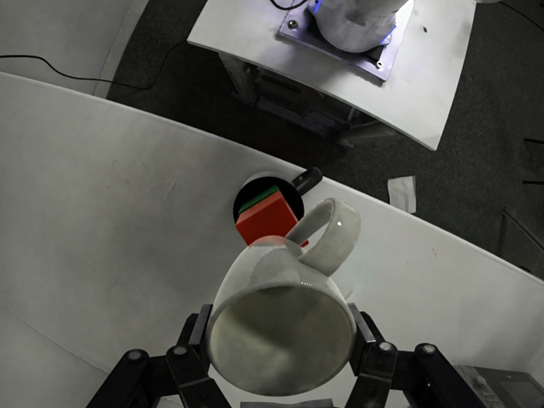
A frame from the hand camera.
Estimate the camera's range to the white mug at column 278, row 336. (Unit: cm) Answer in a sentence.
Measured from the camera, the white mug at column 278, row 336 is 16.9 cm away.
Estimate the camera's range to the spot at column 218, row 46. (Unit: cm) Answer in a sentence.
Measured from the camera, the spot at column 218, row 46 is 51.7 cm away.
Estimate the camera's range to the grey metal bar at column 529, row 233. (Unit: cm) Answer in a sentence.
Measured from the camera, the grey metal bar at column 529, row 233 is 107.8 cm away.
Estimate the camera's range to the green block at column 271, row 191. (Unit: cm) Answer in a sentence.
Measured from the camera, the green block at column 271, row 191 is 30.7 cm away.
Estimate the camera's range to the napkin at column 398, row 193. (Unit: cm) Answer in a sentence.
Measured from the camera, the napkin at column 398, row 193 is 132.2 cm away.
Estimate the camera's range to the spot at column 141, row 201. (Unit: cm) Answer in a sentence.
Measured from the camera, the spot at column 141, row 201 is 42.7 cm away.
